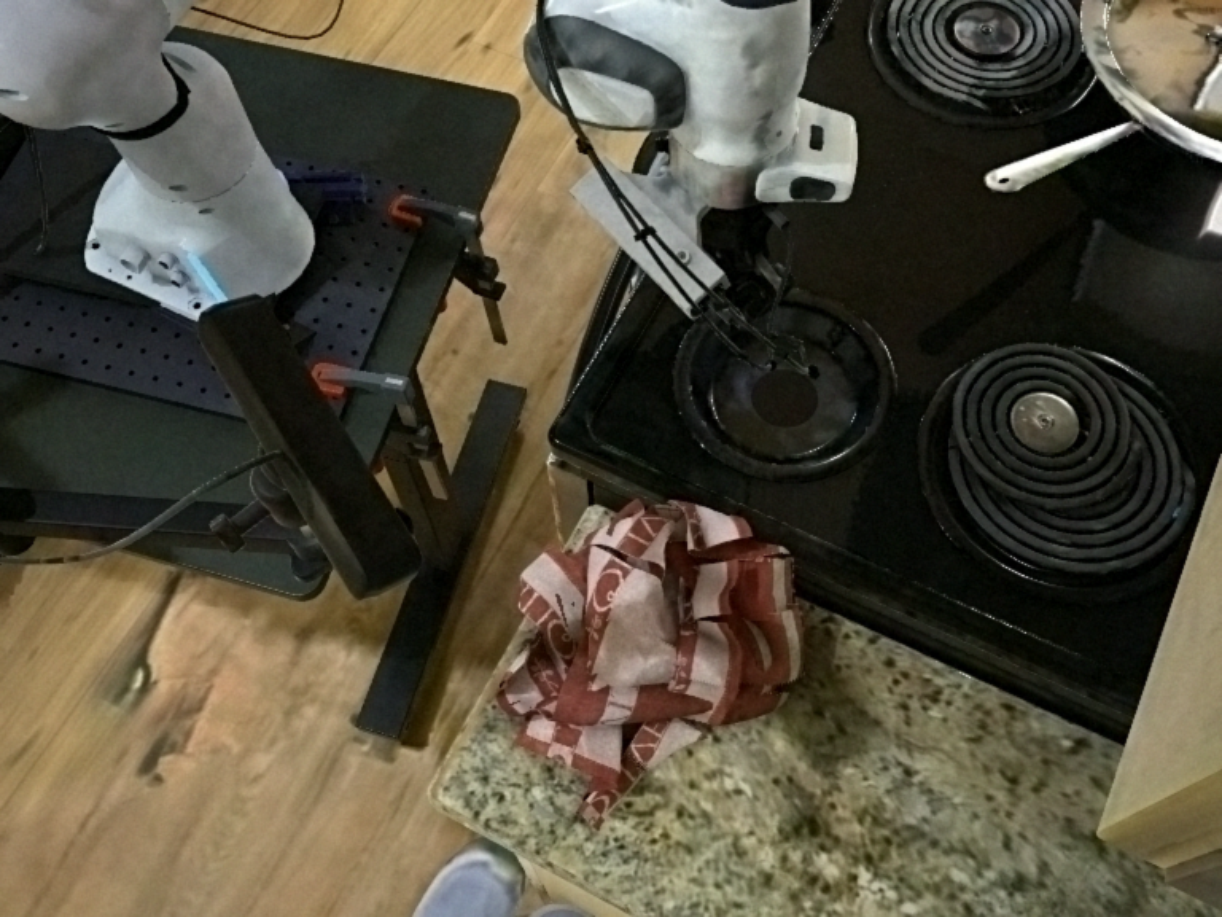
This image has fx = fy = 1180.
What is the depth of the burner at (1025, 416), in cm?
90.0
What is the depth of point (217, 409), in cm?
113.0
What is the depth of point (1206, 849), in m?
0.287
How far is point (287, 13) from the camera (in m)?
2.465
